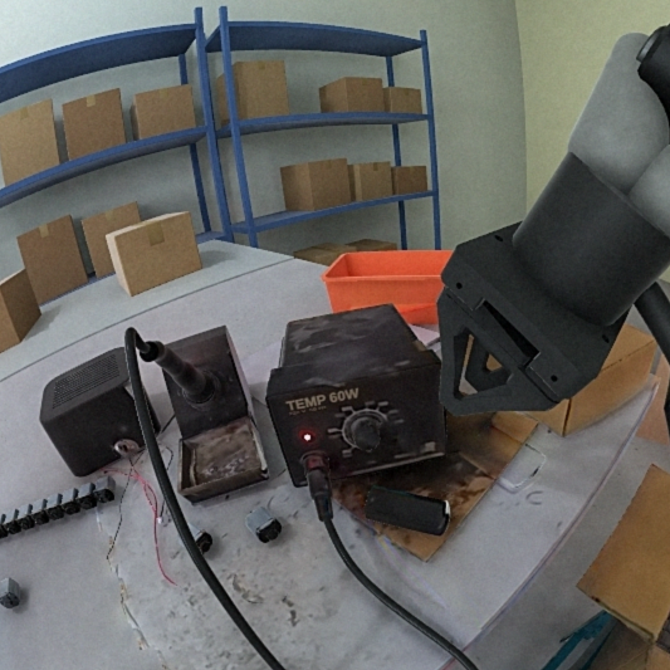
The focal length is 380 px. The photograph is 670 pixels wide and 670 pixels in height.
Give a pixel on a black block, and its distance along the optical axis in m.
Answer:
[421,507], 0.219 m

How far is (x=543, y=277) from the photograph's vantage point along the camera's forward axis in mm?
122

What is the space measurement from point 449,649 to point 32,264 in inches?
79.33

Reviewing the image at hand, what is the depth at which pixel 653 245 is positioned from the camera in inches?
3.54

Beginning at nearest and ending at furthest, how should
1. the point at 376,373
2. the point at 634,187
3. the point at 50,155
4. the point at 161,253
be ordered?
the point at 634,187 < the point at 376,373 < the point at 161,253 < the point at 50,155

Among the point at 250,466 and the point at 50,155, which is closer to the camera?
the point at 250,466

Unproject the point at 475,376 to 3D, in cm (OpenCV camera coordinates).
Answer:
(8.4, 2.4, 21.6)

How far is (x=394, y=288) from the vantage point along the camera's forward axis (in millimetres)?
480

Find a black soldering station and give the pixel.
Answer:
(357,360)

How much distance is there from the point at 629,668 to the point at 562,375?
383 mm

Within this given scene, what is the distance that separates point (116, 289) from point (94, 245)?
0.798m

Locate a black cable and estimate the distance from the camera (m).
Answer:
(190, 546), 0.131 m

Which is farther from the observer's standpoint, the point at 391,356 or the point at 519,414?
the point at 519,414

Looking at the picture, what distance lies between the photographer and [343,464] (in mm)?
256

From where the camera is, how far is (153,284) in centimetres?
93.5

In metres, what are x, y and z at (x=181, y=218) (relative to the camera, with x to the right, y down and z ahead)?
(-0.408, -0.312, 0.934)

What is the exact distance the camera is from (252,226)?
78.31 inches

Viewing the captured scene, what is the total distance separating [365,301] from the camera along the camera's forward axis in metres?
0.500

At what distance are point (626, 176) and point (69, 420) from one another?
16.40 inches

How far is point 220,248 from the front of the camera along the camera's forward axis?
1.262m
